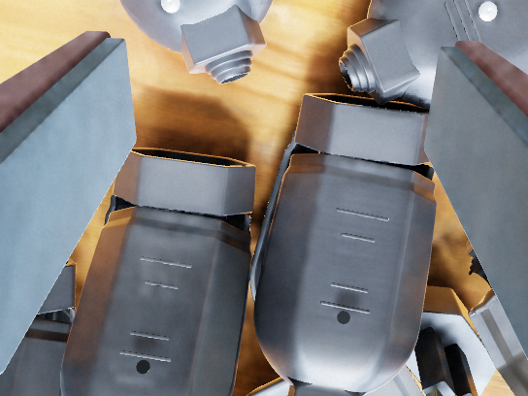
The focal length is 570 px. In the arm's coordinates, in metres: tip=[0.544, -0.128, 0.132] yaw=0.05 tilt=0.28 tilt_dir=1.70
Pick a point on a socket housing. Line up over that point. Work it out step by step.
Socket housing: pixel (341, 320)
Spot straight below the gripper: (287, 79)
Offset right in the image ≈ 0.016 m
Offset up in the image ≈ -0.059 m
Image right, in the arm's axes = (cos(yaw), sin(yaw)) = (cos(0.05), sin(0.05)) = (0.999, 0.050)
Image up, in the arm's axes = (-sin(yaw), cos(yaw)) = (-0.050, 0.999)
Move = offset right · image right + offset up · image up = 0.016 · (0.999, 0.050) + (-0.059) · (-0.050, 0.999) = (0.019, -0.058) m
Goal = tip + move = (0.544, -0.128) + (0.019, -0.058) = (0.563, -0.186) m
Distance to move = √(0.019² + (-0.058)²) = 0.061 m
Lined up before the move (within 0.02 m)? 0.061 ≥ 0.02, so no
